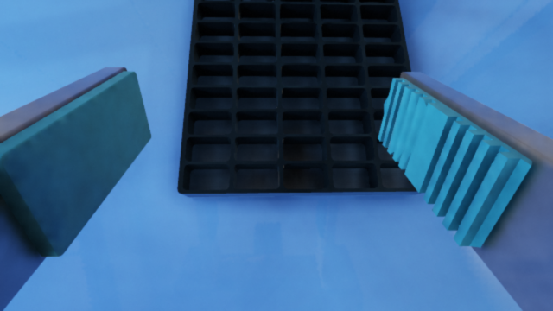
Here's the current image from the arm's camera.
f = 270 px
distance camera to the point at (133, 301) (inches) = 4.4
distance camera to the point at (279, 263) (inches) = 4.6
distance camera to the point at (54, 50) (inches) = 5.7
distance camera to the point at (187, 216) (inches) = 4.8
